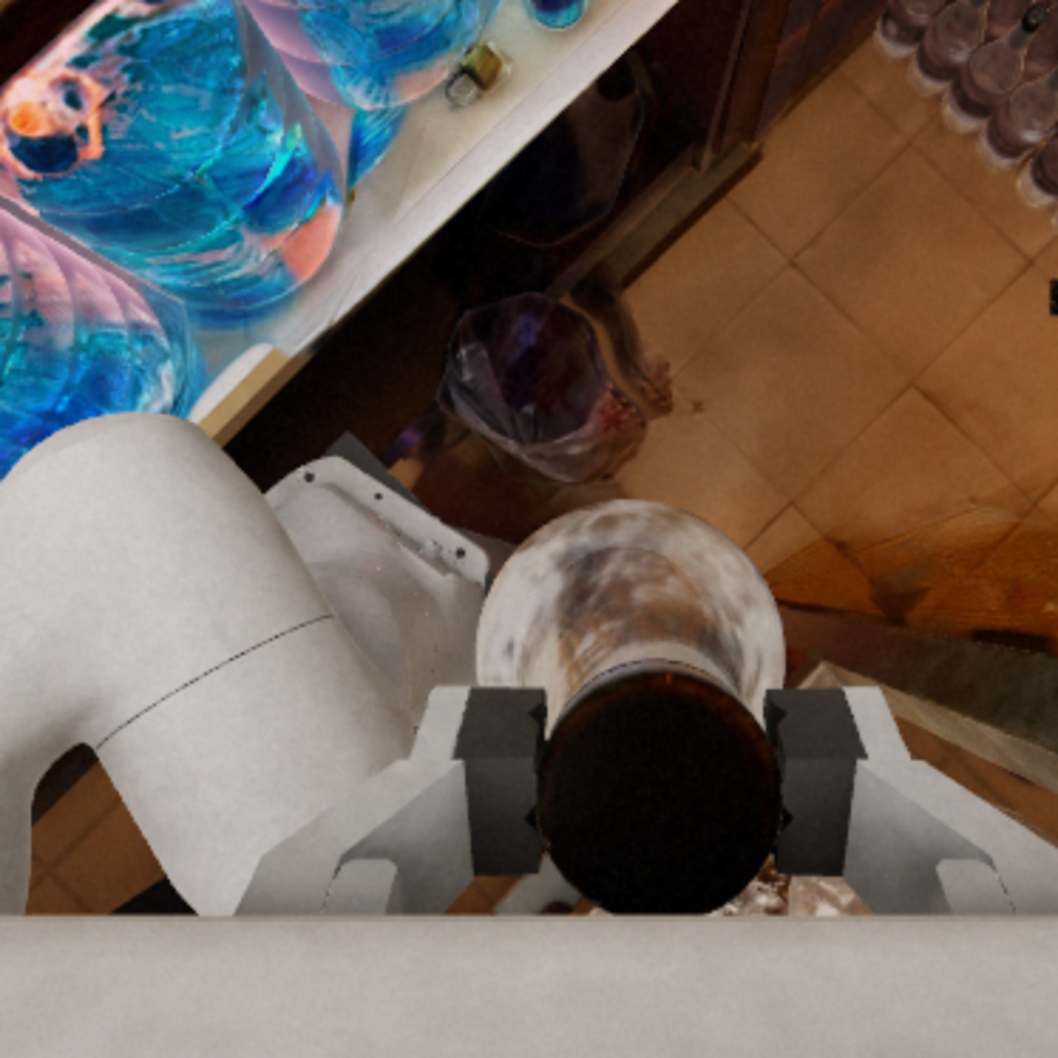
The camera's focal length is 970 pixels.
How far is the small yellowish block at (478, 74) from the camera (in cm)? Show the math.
True size: about 6.7 cm
Endpoints: (452, 101), (497, 57)
Size in the image = sqrt((497 - 452)^2 + (101 - 57)^2) = 63 px
Distance from the camera = focal length * true size / size in the image = 970 * 6.7 / 63 = 103.2 cm
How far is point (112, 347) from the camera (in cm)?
87.7
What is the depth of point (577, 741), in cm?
11.3
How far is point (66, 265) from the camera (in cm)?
85.1
